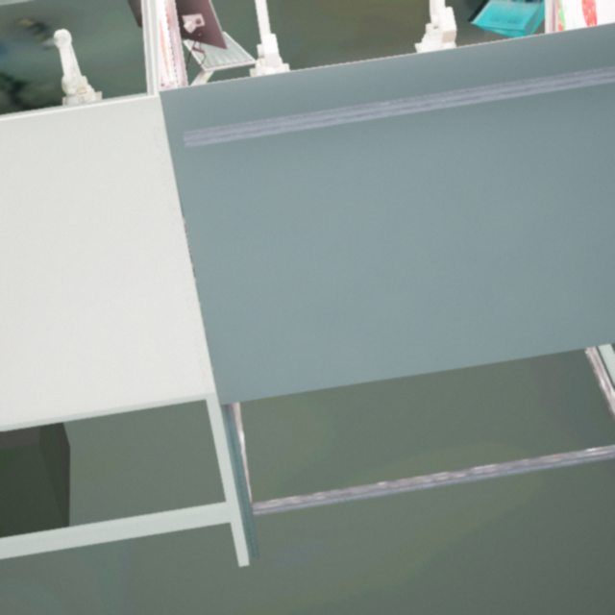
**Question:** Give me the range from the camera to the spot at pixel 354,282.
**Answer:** Depth: 4.02 m.

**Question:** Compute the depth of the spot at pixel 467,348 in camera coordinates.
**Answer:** It's roughly 4.22 m from the lens.

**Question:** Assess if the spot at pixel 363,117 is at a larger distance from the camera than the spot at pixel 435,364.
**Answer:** No

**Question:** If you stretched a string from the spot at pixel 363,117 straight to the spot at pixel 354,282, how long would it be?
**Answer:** Close to 0.54 m.

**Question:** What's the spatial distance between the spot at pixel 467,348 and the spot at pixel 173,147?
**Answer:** Looks like 1.08 m.

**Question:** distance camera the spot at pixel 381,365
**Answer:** It's roughly 4.23 m from the lens.

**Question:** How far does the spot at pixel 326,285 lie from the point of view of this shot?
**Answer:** I'd estimate 4.02 m.

